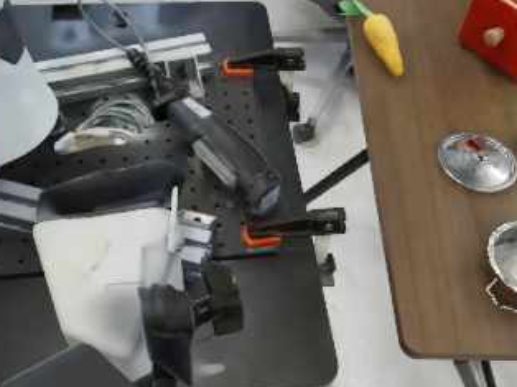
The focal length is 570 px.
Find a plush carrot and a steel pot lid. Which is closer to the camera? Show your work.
Plush carrot: at (377, 23), depth: about 81.1 cm
Steel pot lid: at (460, 162), depth: about 70.1 cm
Compare the depths: 70.1 < 81.1
Closer to the camera: steel pot lid
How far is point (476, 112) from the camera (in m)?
0.765
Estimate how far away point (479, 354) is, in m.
0.552
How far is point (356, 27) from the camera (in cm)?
86.3
